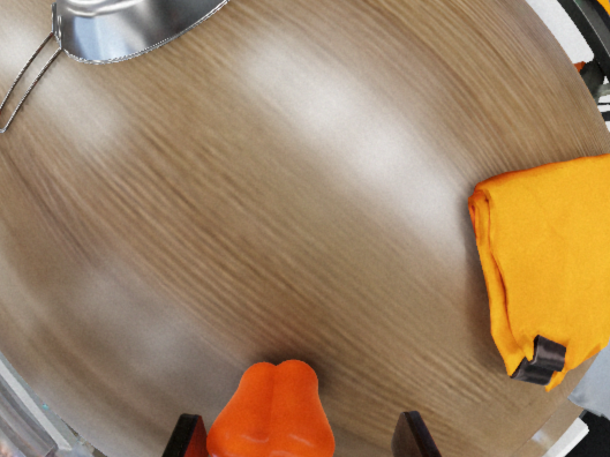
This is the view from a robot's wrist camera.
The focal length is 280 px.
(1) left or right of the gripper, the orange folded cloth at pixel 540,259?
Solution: For the orange folded cloth at pixel 540,259, it's right.
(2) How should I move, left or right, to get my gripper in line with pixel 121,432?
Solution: Left, judging by the image.
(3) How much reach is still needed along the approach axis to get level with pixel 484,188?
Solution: Approx. 2.9 centimetres.
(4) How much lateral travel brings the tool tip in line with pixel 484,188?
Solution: Looks like 8.1 centimetres right.
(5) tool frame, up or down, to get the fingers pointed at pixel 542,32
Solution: In the end effector's frame, pointing straight at pixel 542,32 requires the gripper to move up.
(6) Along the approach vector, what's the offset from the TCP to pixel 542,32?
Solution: 4.3 centimetres more.
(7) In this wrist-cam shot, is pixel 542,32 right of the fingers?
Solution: Yes.
